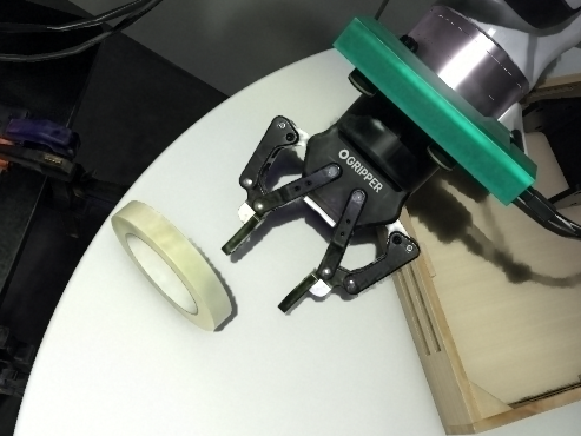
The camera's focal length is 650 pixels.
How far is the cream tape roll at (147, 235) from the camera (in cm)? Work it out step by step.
Actual size ≈ 10.7 cm
Edges: (122, 208), (222, 321)
Size in the image = √((222 - 122)² + (321 - 208)²) = 151 px
Distance from the camera = focal length · actual size / size in the image = 650 · 10.7 / 151 = 46.1 cm
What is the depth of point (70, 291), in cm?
52.1
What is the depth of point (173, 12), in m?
1.647
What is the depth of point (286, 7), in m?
1.414
